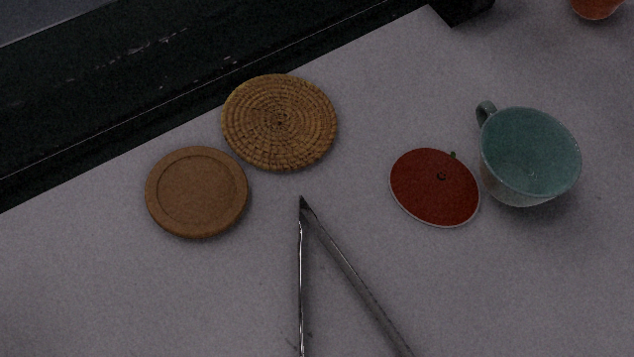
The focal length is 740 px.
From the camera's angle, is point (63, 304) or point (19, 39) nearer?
point (63, 304)

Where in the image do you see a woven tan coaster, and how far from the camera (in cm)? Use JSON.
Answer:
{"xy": [258, 109], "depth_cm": 70.4}

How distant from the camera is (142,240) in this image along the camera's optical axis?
636 millimetres

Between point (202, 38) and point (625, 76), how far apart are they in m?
0.440

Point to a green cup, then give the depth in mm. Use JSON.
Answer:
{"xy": [535, 147], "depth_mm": 689}

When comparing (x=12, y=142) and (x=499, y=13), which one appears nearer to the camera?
(x=12, y=142)

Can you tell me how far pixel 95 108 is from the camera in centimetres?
70.0

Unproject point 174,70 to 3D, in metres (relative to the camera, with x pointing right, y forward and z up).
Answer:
(-0.140, 0.729, 0.106)

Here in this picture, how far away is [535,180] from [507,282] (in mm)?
105

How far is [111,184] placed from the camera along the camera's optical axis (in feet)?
2.163

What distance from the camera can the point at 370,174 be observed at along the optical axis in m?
0.689

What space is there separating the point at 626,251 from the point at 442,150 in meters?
0.189

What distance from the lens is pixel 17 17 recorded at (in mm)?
742

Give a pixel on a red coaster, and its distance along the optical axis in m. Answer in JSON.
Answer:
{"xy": [429, 195], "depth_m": 0.681}

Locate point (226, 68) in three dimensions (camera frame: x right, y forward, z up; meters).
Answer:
(-0.090, 0.737, 0.109)

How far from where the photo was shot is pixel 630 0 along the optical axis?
83.1 centimetres

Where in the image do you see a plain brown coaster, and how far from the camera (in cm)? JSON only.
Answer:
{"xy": [212, 183], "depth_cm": 66.0}

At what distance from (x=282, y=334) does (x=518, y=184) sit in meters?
0.261

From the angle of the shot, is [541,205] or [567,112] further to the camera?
[567,112]

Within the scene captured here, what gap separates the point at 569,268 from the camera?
661mm

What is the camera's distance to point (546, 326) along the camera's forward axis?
0.631 meters
